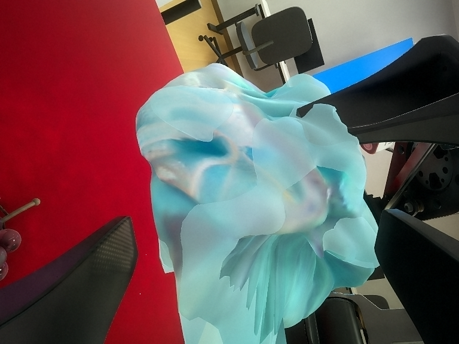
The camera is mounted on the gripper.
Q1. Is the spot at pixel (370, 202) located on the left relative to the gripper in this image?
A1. Nope.

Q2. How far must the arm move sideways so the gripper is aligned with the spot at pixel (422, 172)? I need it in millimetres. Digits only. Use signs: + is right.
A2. +114

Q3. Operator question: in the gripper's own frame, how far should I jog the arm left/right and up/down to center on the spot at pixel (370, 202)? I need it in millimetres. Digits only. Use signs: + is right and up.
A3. [+94, -40]

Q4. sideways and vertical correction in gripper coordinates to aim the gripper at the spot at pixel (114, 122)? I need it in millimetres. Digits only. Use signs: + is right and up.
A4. [-167, -28]

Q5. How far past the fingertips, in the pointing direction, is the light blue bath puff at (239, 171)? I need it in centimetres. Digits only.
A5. 0.7

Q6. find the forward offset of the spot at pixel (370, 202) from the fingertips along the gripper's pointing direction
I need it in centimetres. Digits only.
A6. 9.3

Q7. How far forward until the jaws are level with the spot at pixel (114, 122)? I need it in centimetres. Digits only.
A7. 26.7

